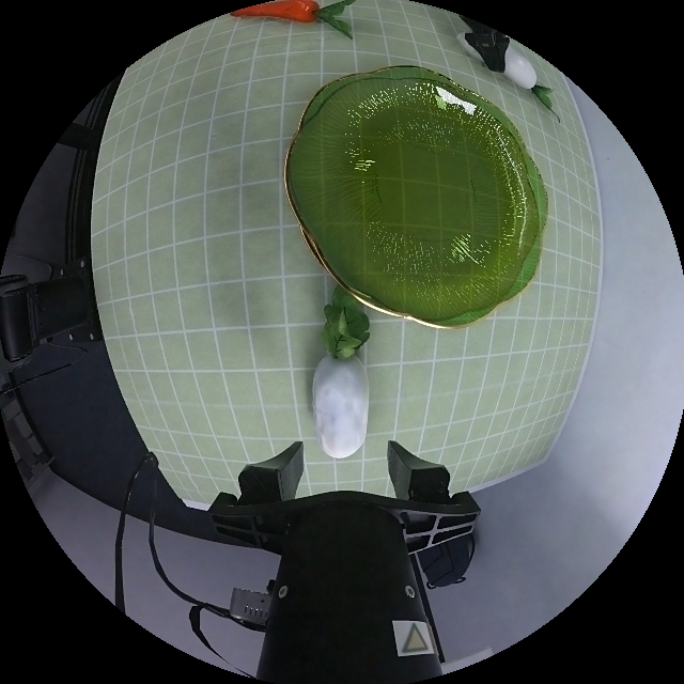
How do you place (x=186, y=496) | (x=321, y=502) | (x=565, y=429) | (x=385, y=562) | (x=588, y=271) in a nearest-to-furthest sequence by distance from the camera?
(x=385, y=562) < (x=321, y=502) < (x=588, y=271) < (x=186, y=496) < (x=565, y=429)

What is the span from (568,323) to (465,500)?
34.5 cm

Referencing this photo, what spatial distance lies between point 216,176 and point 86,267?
22.6 centimetres

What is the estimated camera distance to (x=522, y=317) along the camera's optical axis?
0.246m

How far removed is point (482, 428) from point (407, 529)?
0.272 meters

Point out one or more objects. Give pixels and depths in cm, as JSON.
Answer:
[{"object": "white radish", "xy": [339, 417], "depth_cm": 20.4}, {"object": "green plate", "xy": [456, 183], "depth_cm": 17.5}]

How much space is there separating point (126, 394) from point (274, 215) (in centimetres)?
32.0

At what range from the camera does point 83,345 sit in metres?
0.918

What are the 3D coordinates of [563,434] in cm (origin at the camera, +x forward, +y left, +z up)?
(34.4, -49.6, -20.7)

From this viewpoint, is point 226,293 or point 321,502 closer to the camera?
point 321,502

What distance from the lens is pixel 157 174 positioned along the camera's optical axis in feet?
0.532

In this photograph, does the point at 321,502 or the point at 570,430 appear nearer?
the point at 321,502

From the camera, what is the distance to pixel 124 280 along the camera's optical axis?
196mm

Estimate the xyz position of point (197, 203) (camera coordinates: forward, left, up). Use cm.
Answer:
(18.2, 14.5, 13.9)

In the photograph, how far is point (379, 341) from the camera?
242 millimetres

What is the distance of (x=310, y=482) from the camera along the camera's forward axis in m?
0.305

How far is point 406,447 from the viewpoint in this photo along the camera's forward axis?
29.4 cm

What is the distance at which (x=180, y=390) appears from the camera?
0.805 ft
